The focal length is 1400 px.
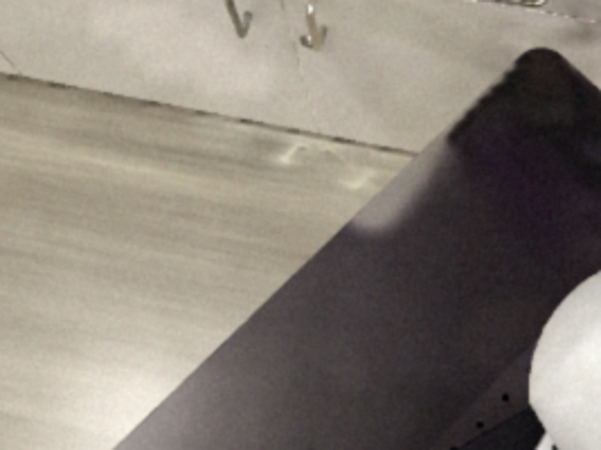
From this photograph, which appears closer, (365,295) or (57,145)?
(365,295)

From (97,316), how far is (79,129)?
25.4 centimetres

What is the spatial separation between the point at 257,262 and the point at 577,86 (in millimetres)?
856

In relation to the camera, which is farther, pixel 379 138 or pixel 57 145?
pixel 57 145

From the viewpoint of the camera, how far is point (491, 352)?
38.70 inches

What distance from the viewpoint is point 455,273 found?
99.7 cm

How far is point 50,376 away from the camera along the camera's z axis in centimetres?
181.4

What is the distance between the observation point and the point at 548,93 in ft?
3.342

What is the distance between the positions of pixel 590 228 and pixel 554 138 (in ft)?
0.232

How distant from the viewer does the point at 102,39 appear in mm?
1588

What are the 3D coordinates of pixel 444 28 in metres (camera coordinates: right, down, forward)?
(0.135, -0.184, 1.304)

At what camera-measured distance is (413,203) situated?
3.316ft

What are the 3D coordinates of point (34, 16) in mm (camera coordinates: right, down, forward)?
(-296, -232, 1562)

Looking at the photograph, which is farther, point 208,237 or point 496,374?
point 208,237

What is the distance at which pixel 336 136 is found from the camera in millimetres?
1774

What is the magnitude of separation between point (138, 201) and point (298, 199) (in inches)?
8.32

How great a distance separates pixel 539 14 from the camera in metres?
1.219
